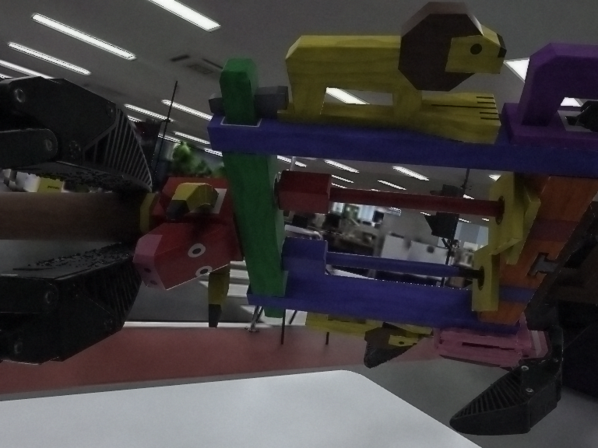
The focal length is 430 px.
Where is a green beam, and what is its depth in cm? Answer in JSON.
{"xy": [247, 194], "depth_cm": 16.4}
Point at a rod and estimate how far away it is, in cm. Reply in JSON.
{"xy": [303, 192], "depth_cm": 16.2}
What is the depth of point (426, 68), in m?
0.122
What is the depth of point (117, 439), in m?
0.466
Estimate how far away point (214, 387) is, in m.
0.642
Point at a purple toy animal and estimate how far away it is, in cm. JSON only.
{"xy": [556, 65], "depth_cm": 11.6}
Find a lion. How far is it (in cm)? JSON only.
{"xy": [441, 59], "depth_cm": 11.9}
